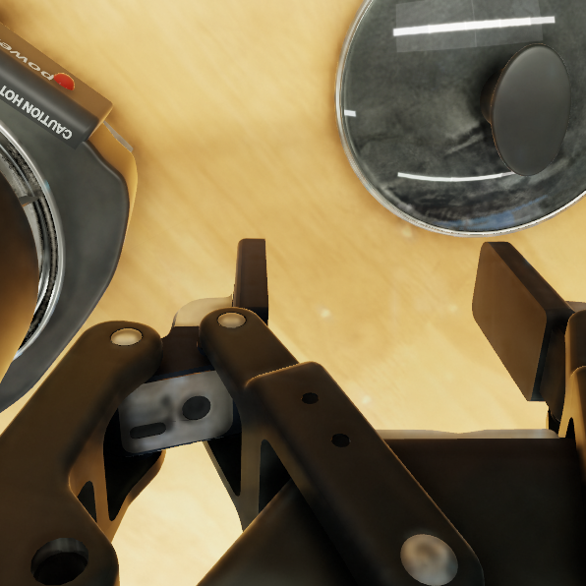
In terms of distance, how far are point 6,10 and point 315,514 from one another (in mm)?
313

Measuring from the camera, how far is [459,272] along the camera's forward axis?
39.3 centimetres

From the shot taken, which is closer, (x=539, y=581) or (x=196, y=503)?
(x=539, y=581)

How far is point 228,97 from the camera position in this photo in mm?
331

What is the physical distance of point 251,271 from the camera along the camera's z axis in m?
0.139

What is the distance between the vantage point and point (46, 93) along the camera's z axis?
0.265m

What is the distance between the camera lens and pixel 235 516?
1.567ft

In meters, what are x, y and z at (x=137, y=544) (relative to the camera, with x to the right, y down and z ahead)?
(-0.113, 0.178, 0.484)

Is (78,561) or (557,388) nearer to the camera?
(78,561)

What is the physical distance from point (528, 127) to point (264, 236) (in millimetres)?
156

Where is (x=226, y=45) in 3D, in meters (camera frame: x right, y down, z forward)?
(-0.034, -0.128, 0.318)

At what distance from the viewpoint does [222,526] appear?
482 mm

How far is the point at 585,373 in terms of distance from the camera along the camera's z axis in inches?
3.99

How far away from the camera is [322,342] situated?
41.1 cm

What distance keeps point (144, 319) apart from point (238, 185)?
104mm

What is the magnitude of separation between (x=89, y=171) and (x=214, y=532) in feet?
0.997

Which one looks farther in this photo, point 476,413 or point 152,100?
point 476,413
